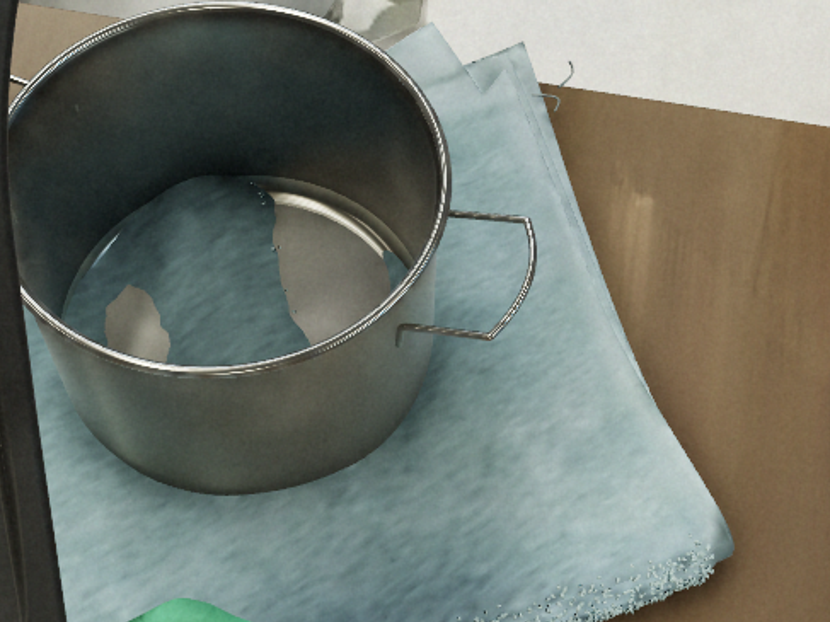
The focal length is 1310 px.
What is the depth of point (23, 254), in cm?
28.4
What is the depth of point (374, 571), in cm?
29.9
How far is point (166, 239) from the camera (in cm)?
33.5
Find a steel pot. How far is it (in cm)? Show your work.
Position in the image: (220, 431)
Opposite edges: (75, 42), (396, 429)
Span in pixels = sqrt((396 - 75)^2 + (429 - 42)^2) = 503 px
True span: about 11.1 cm
Depth = focal length * true span / span in pixels = 1310 * 11.1 / 503 = 28.9 cm
